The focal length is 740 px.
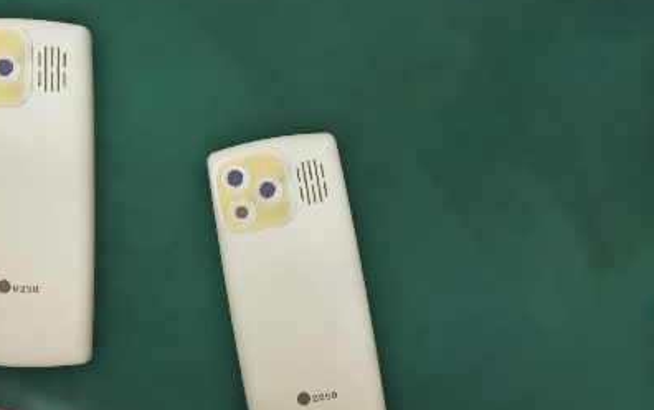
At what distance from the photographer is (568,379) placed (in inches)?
11.95

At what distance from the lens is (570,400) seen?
304 millimetres

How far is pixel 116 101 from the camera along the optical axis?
29.7cm

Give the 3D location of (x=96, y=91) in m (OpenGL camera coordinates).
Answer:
(-0.091, 0.045, -0.297)

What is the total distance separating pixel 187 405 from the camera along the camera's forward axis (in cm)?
29.9

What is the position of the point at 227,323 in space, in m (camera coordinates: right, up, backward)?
(-0.041, -0.048, -0.299)

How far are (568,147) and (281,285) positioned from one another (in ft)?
0.421

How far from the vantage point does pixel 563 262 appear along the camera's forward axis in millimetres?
303

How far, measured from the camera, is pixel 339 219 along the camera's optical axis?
29.0cm

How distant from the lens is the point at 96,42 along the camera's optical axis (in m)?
0.297

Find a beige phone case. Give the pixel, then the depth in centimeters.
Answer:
[303,377], 29.0 centimeters

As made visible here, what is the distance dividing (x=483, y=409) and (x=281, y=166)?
5.10 inches

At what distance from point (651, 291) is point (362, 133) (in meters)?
0.136

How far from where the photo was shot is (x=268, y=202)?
28.8 centimetres
